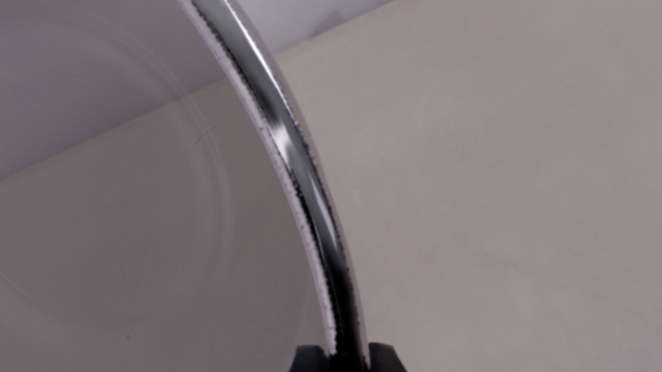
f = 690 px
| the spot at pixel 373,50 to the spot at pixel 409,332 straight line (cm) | 14.2 |
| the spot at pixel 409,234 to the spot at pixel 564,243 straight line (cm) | 6.1 |
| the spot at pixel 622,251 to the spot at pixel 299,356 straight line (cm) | 15.9 |
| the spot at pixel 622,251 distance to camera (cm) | 23.5 |
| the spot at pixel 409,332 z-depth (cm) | 25.9 |
